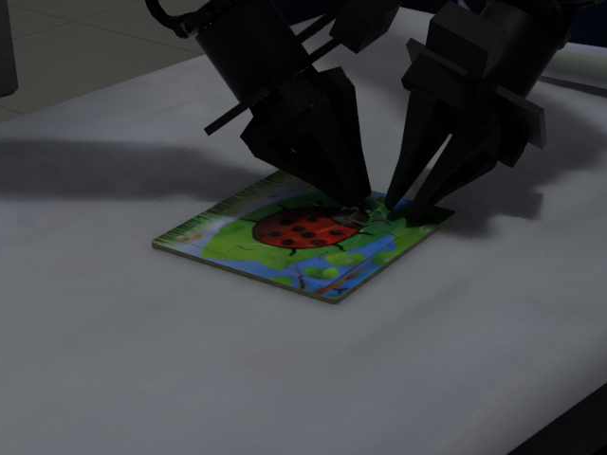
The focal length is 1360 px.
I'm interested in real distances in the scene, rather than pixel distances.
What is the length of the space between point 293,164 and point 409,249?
0.10 m

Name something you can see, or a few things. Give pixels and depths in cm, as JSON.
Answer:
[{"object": "ladybug puzzle board", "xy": [350, 285], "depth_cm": 82.7}]

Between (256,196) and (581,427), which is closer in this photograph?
(581,427)

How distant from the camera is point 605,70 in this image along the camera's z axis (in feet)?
3.66

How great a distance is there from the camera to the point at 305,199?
37.31 inches

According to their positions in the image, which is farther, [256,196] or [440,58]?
[256,196]

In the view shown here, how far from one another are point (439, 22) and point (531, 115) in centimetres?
9.8

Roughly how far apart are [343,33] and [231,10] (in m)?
0.08

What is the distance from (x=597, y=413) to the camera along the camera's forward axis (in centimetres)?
72.9

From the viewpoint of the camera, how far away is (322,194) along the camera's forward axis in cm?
95.4

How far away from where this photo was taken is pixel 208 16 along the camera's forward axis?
0.88 meters

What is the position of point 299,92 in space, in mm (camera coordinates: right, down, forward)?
(-3, -87, 878)

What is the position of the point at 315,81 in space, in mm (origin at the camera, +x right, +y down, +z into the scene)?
(8, -97, 897)

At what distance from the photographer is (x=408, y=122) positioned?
0.89 m

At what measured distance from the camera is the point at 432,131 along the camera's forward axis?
90.8 cm

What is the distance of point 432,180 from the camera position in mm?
887

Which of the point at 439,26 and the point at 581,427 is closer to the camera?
the point at 581,427

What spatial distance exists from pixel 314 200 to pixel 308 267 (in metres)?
0.10
